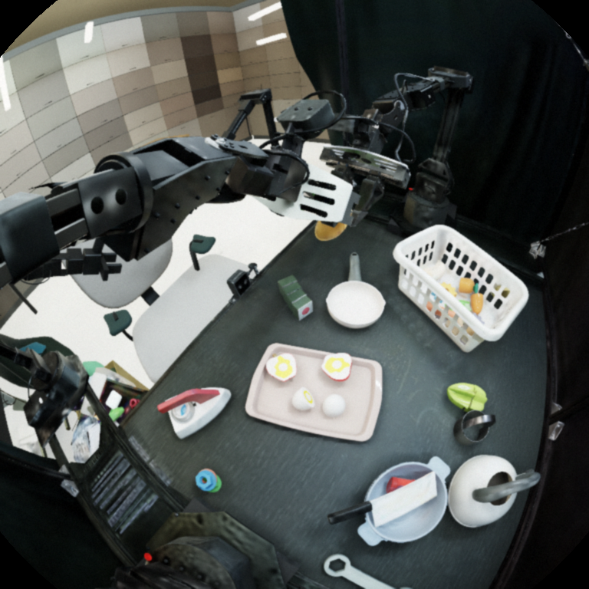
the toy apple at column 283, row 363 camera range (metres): 0.447
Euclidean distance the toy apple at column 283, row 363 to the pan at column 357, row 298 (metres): 0.219
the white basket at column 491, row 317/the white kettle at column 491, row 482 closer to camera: white kettle
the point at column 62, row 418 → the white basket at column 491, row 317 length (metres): 0.993
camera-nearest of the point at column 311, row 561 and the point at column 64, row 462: point at column 311, row 561
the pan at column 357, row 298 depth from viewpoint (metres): 0.554
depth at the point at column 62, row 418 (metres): 0.367
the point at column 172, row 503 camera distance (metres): 0.292
